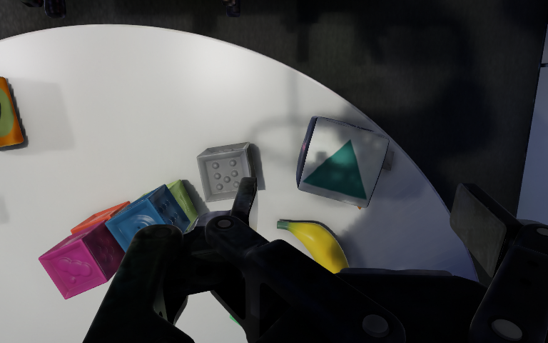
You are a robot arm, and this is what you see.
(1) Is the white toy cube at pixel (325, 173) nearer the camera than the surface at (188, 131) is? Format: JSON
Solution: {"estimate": true}
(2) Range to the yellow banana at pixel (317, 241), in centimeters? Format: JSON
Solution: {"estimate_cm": 43.5}
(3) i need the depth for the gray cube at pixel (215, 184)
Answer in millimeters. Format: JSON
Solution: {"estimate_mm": 405}
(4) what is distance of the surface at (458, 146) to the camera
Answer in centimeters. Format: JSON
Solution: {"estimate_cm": 117.5}
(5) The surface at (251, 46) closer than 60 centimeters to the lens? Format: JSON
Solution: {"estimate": false}
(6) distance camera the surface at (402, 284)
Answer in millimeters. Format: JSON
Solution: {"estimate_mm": 91}
